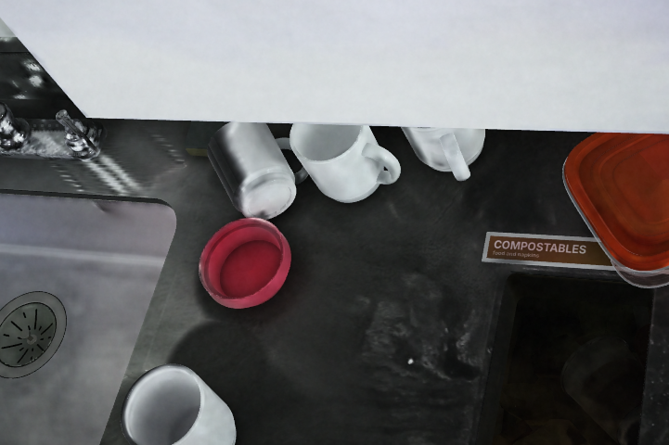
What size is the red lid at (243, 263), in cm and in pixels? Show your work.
True size ~ 9.4 cm
Endpoints: (208, 292), (281, 234)
Size in the image = sqrt((281 - 208)**2 + (292 - 234)**2) = 93 px
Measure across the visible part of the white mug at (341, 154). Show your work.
True size ~ 7.6 cm
Endpoints: (310, 176), (372, 133)
Size in the image = sqrt((372 - 310)**2 + (176 - 133)**2) = 75 px
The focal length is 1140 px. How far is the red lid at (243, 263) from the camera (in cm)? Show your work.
Depth = focal length * true size / size in the image = 1140 * 9.4 / 93 = 115.2 cm
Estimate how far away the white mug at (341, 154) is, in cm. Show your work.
Depth = focal length * true size / size in the image = 1140 * 7.6 / 75 = 115.5 cm
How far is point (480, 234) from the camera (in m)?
1.11
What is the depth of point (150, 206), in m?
1.29
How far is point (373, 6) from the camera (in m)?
0.56
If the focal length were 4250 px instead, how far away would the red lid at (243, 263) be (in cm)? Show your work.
Depth = focal length * true size / size in the image = 4250 * 9.4 / 93 = 429.6 cm
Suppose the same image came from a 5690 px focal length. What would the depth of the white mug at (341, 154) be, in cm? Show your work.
Depth = focal length * true size / size in the image = 5690 * 7.6 / 75 = 576.6 cm
